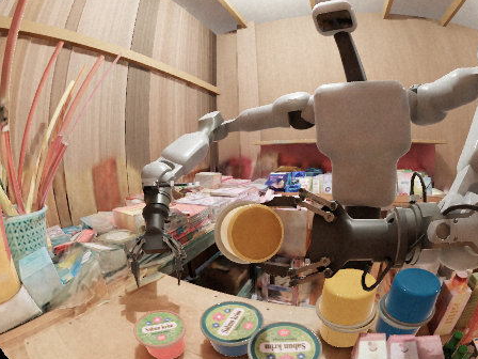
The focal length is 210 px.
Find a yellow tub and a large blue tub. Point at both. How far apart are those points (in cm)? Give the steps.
Yellow tub: at (261, 235), depth ~ 26.0 cm
Large blue tub: at (419, 290), depth ~ 21.6 cm
Gap in the image plane ~ 28.4 cm
Depth gap = 26.0 - 21.6 = 4.4 cm
Total distance = sqrt(gap in the image plane**2 + depth gap**2) = sqrt(28.4**2 + 4.4**2) = 28.7 cm
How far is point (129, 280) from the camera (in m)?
0.46
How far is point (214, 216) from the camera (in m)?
1.00
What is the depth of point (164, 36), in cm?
144.1
